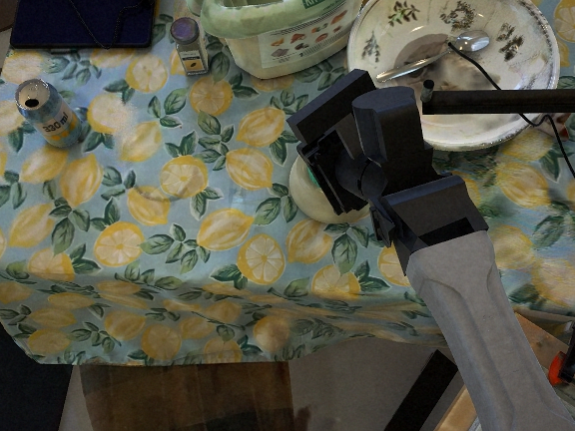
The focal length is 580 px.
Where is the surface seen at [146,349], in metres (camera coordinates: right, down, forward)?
(-0.278, 0.264, 1.134)

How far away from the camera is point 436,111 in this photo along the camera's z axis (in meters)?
0.701

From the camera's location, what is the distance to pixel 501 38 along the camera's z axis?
3.230ft

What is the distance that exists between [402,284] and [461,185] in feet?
1.370

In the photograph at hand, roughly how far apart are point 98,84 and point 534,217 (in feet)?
2.509

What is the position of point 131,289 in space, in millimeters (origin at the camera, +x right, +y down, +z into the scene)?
(-262, 125, 967)

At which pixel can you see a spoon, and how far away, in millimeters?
(473, 38), 977 millimeters

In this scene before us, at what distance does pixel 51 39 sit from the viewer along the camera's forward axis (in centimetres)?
104.2

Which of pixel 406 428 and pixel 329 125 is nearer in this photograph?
pixel 329 125

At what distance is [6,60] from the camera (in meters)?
1.044

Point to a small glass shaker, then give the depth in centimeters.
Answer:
(195, 59), 97.0 centimeters

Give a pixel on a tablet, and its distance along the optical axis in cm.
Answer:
[48,28], 105.0 cm

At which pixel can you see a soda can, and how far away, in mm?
[36, 95], 878 mm

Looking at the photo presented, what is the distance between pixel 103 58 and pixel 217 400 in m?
0.676

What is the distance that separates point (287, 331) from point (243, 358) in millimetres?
105

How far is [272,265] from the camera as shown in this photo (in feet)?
2.946

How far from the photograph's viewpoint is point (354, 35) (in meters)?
0.950

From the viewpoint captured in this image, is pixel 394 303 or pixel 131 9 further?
pixel 131 9

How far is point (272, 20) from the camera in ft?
2.640

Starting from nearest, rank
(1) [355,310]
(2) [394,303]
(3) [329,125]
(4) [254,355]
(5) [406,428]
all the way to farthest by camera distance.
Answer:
1. (3) [329,125]
2. (2) [394,303]
3. (1) [355,310]
4. (4) [254,355]
5. (5) [406,428]

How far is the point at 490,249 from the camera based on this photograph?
457mm
